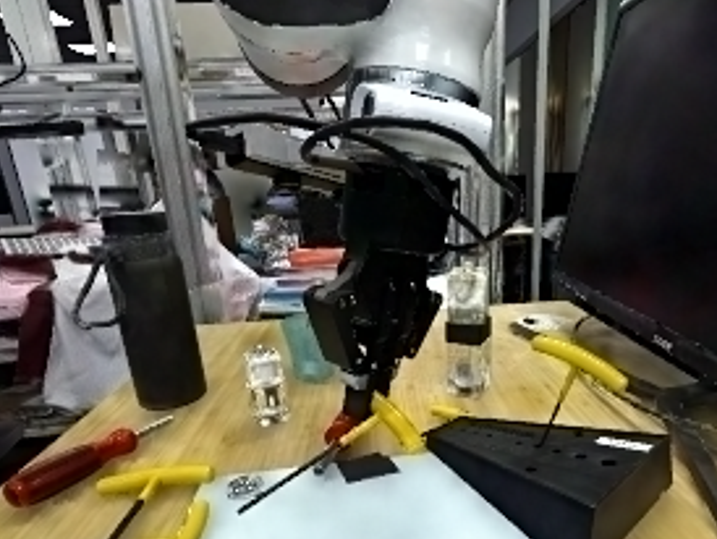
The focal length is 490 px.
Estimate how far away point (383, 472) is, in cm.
44.3
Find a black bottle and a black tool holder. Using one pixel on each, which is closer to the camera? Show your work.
Black bottle: at (168, 375), depth ≈ 58.5 cm
Black tool holder: at (561, 495), depth ≈ 33.3 cm
Compare the depths: 33.3 < 58.5
Answer: black tool holder
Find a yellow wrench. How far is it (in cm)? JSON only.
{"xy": [414, 438], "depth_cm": 32.9}
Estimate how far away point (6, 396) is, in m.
1.148
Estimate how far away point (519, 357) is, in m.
0.718
